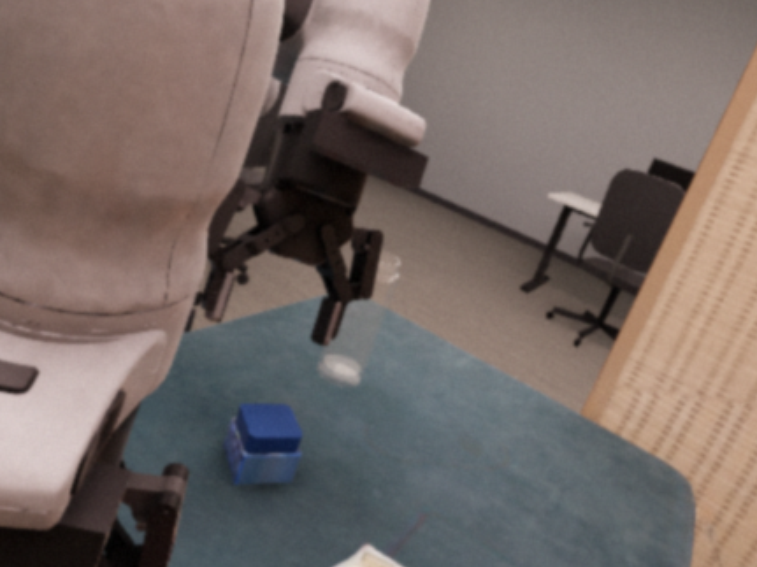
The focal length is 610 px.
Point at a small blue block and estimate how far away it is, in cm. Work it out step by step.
Pixel: (271, 430)
Edge pixels: (262, 403), (262, 482)
Size in the image = 482 - 403 = 79 px
Actual size ~ 7.9 cm
Depth = focal length * actual size / size in the image = 610 * 7.9 / 79 = 61.0 cm
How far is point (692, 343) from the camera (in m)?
0.990
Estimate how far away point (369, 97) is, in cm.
40.8
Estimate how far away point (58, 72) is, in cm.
15.8
